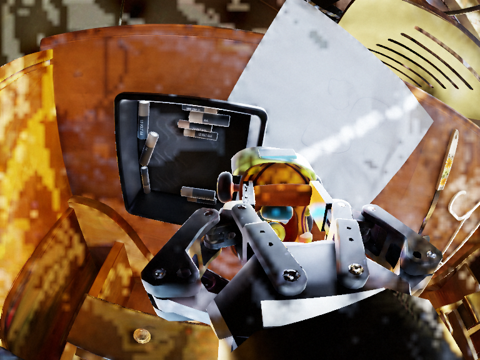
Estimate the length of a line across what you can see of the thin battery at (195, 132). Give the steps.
Real span ≈ 4.3 cm
Endpoints: (183, 131), (217, 136)
Span in the image = sqrt((217 - 183)^2 + (136 - 131)^2) = 34 px
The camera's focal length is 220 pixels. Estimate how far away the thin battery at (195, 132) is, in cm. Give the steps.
Depth = focal length * real span / span in the image = 220 * 4.3 / 34 = 27.8 cm
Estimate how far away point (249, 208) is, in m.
0.122
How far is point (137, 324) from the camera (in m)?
0.234
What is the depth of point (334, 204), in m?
0.124
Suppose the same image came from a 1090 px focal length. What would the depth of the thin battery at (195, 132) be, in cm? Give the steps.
Depth = focal length * real span / span in the image = 1090 * 4.3 / 34 = 137.9 cm
